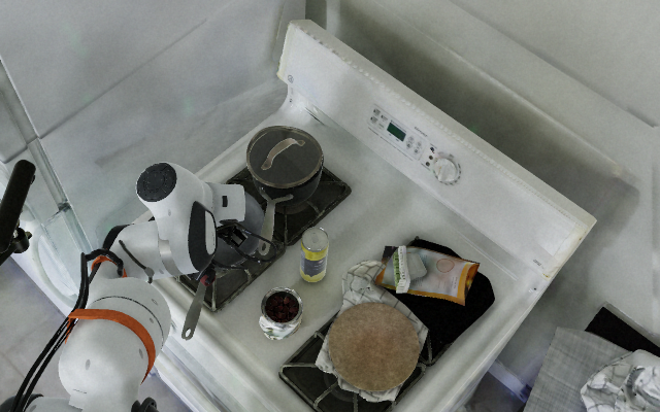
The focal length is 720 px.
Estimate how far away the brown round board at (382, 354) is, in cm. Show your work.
True span ≈ 18.1 cm
Endpoints: (341, 314), (406, 378)
Apparent span = √((406 − 341)² + (378 − 314)²) = 91 px
Depth = focal length × true span / apparent span = 720 × 18.1 / 91 = 143.2 cm
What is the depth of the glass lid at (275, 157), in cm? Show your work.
True span ≈ 16.3 cm
Endpoints: (246, 157), (322, 157)
Apparent span = 322 − 246 = 76 px
Depth = focal length × true span / apparent span = 720 × 16.3 / 76 = 154.4 cm
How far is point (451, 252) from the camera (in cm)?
156.7
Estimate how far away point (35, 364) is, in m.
0.829
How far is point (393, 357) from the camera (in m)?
1.424
